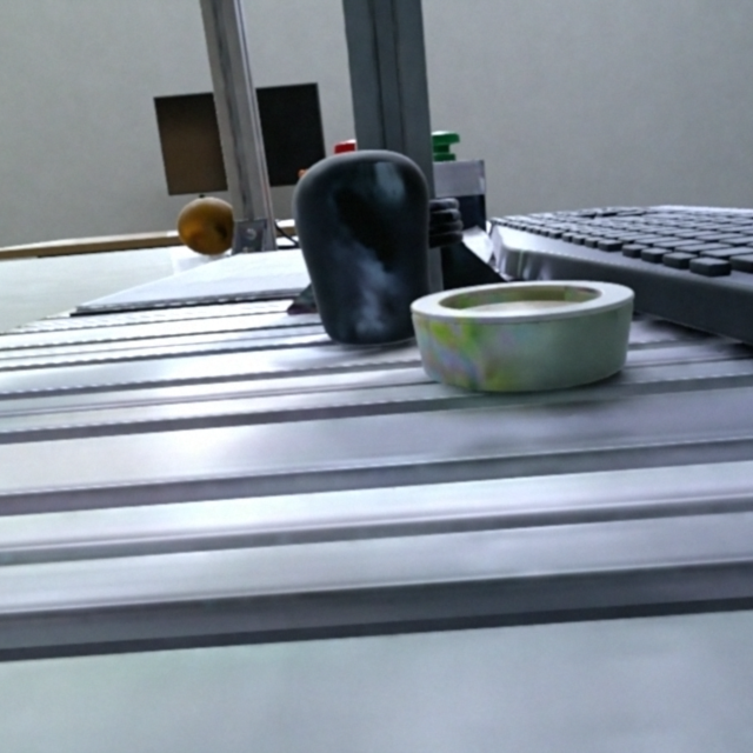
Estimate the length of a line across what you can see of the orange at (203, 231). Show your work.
Physical span ≈ 5.5 cm
Edges: (201, 255), (208, 197)
Apparent span = √((208 − 201)² + (255 − 197)²) = 58 px
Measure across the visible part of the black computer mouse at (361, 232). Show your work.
Physical span ≈ 5.7 cm
Edges: (359, 151), (364, 345)
Apparent span = √((364 − 359)² + (345 − 151)²) = 194 px
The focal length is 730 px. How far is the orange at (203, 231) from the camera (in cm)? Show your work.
Depth = focal length × physical span ÷ apparent span = 730 × 5.5 ÷ 58 = 69.2 cm
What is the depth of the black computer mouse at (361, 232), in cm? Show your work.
Depth = focal length × physical span ÷ apparent span = 730 × 5.7 ÷ 194 = 21.4 cm
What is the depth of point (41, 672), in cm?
7.5
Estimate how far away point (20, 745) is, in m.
0.065
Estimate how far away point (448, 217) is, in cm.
27.6
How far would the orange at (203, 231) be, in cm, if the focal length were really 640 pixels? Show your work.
Depth = focal length × physical span ÷ apparent span = 640 × 5.5 ÷ 58 = 60.7 cm
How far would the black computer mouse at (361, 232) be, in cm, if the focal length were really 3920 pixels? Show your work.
Depth = focal length × physical span ÷ apparent span = 3920 × 5.7 ÷ 194 = 115.2 cm
